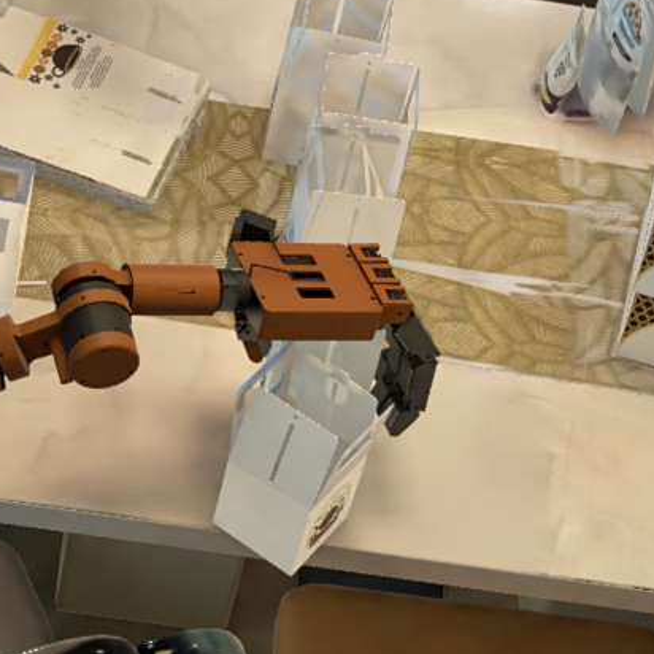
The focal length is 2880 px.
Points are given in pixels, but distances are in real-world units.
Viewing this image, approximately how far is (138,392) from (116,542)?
531mm

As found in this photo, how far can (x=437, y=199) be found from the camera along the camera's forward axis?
3290mm

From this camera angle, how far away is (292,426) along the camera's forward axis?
2.935 m

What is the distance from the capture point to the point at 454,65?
3444mm

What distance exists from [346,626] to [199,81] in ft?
2.105

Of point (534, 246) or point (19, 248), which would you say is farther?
point (534, 246)

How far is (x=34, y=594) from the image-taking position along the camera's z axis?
10.372ft

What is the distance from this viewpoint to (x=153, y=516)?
9.596 feet

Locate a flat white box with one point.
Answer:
(64,108)

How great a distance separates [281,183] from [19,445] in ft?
1.627

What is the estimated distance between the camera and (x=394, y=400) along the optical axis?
2896mm

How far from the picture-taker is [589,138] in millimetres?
3404

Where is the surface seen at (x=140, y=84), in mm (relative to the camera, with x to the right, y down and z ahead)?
(-212, -275, 3266)

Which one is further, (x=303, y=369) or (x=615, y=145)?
(x=615, y=145)

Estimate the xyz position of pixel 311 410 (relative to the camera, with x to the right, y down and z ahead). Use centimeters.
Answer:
(-1.5, 8.4, 289.9)

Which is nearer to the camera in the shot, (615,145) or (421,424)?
(421,424)

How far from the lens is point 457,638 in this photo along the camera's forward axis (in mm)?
3204

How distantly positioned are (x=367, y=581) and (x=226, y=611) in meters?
0.264
